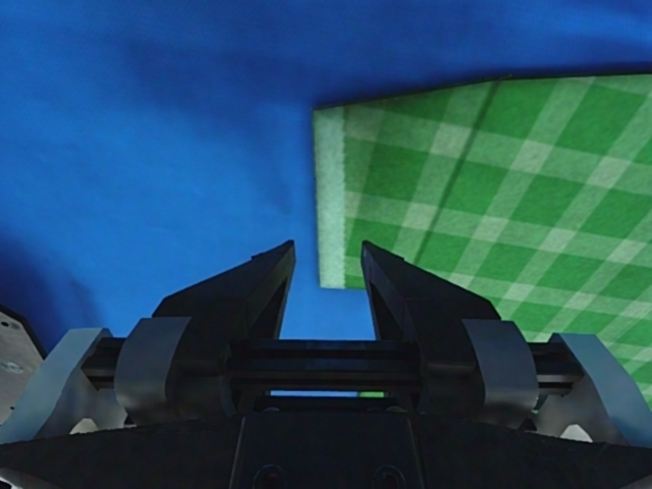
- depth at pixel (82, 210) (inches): 6.7
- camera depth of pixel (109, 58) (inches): 5.0
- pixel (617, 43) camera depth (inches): 4.8
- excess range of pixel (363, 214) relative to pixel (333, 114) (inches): 1.1
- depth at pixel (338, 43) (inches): 4.9
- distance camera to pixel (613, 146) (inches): 5.5
